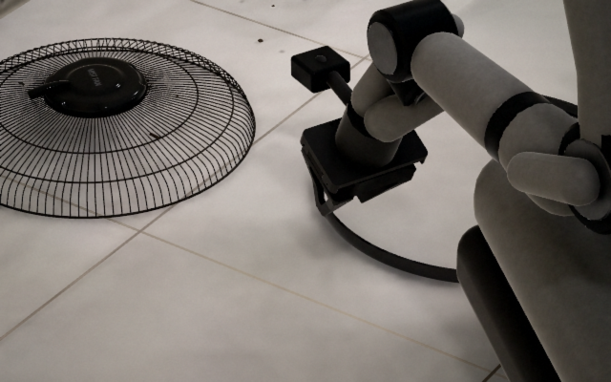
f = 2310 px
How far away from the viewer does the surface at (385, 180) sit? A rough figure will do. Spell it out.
Seven feet.
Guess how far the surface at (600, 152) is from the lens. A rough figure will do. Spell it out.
Six feet.
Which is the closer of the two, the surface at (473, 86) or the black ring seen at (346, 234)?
The surface at (473, 86).
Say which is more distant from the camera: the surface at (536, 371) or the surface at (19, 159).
The surface at (19, 159).
